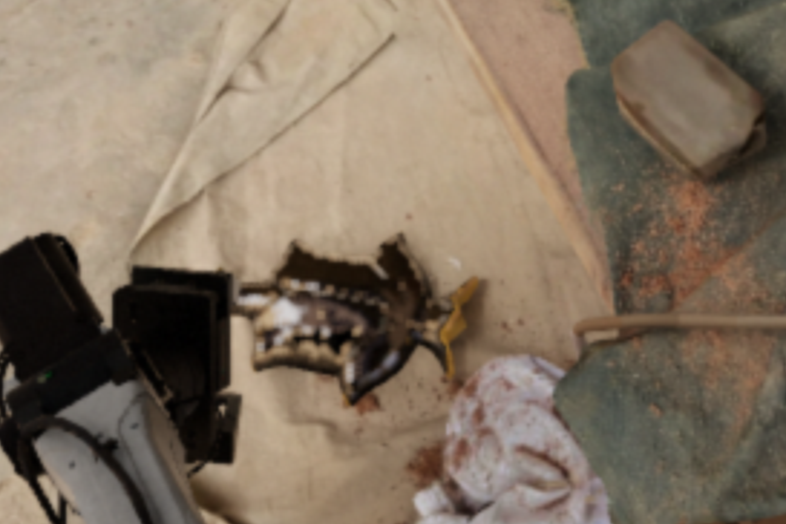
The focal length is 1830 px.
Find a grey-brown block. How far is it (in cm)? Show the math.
Pixel: (695, 93)
Opposite edges: (630, 44), (743, 157)
Size in pixels = √((743 − 630)² + (157 − 44)²) = 160 px
True size ≈ 8.9 cm
Depth = focal length × true size / size in pixels = 1830 × 8.9 / 160 = 101.8 cm
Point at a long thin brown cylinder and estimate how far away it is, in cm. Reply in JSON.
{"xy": [741, 318], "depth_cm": 94.5}
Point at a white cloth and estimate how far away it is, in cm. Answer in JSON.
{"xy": [542, 499], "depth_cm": 109.9}
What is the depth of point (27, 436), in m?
0.897
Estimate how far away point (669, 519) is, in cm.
91.8
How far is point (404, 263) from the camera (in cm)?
133.1
